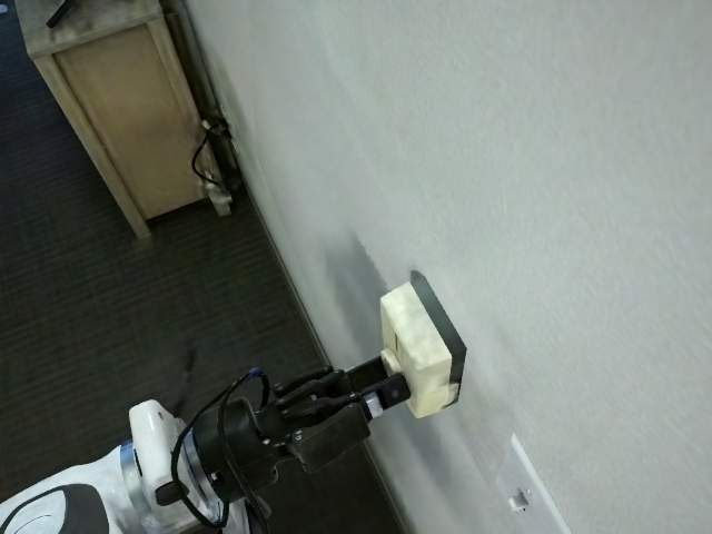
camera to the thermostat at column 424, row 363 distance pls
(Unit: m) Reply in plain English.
Somewhere near 0.53 metres.

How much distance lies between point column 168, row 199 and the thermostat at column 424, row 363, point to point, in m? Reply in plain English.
Looks like 1.71 metres.

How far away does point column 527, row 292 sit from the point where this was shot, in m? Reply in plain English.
0.38 metres, roughly.

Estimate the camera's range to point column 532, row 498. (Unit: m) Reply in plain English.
It's roughly 0.51 metres from the lens.

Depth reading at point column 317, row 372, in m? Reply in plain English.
About 0.64 metres.

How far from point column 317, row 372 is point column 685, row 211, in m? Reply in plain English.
About 0.45 metres apart.

